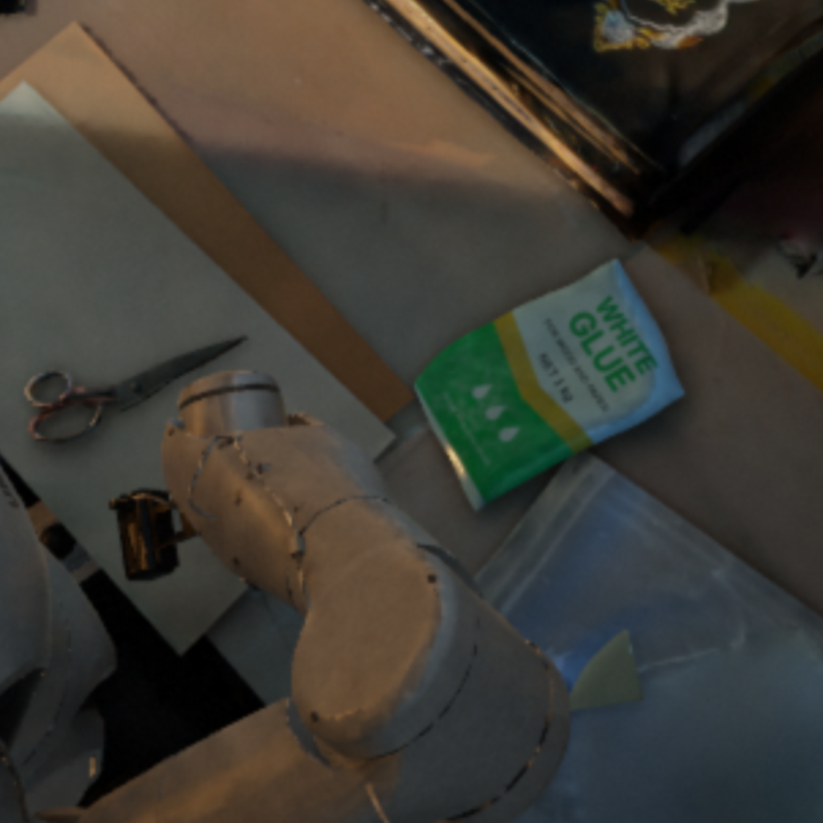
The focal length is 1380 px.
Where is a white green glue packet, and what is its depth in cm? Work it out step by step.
Position in the image: (535, 380)
Opposite edges: (439, 440), (656, 322)
Apparent size = √((656 − 439)² + (440 − 322)²) = 247 px
Physical size ≈ 21.5 cm
Distance from the camera = focal length × physical size / apparent size = 1380 × 21.5 / 247 = 120.1 cm
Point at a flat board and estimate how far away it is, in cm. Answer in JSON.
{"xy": [260, 262], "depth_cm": 131.1}
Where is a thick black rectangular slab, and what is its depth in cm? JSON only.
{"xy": [609, 6], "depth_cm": 115.8}
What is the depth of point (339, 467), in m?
0.816
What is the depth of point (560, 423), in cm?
117.9
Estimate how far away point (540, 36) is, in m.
1.161
